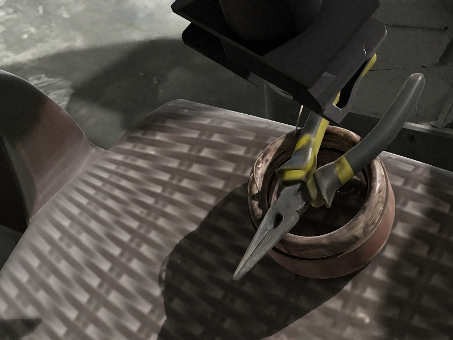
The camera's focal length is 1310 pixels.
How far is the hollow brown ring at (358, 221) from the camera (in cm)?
93.3
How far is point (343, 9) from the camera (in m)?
0.735
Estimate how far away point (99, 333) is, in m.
0.941
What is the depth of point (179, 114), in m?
1.047
